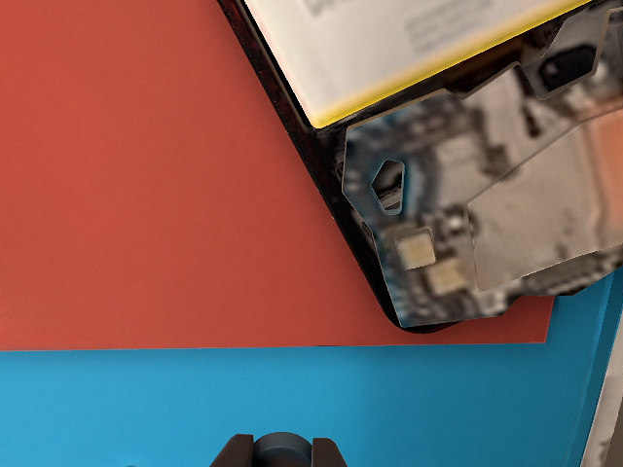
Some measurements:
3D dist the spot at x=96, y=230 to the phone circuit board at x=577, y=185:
9 cm
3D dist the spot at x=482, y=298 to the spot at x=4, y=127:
9 cm
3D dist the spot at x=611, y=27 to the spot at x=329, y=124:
5 cm
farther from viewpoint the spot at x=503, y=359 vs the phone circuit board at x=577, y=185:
the spot at x=503, y=359
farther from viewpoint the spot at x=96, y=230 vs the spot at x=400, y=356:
the spot at x=400, y=356
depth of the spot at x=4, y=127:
13 cm
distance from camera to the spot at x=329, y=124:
12 cm
